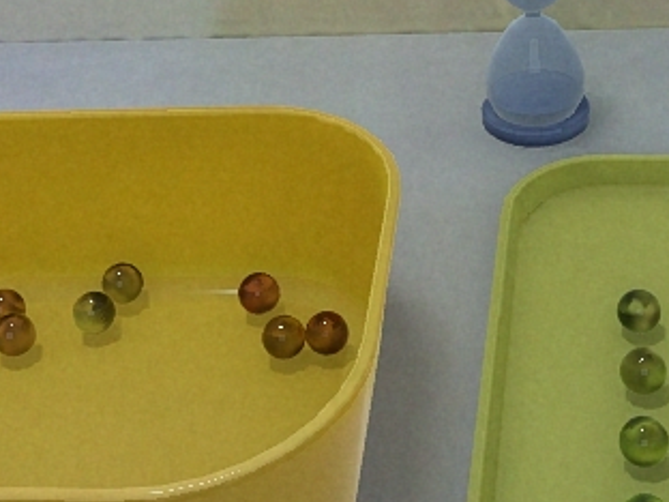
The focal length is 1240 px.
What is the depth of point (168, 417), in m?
0.352
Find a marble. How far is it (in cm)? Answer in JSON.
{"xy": [640, 447], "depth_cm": 31.4}
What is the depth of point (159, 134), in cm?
38.3
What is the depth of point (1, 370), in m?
0.375
